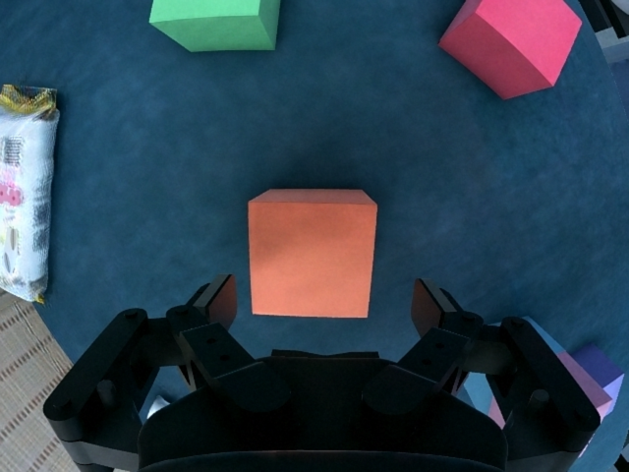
**How wide is the orange cube at (330, 276) from the gripper's point of view?
a: 25 mm
b: 71 mm
c: 42 mm**
b

**what is distance of the orange cube at (330, 276) to the camera
a: 92 mm
b: 735 mm
c: 368 mm
d: 184 mm**
d

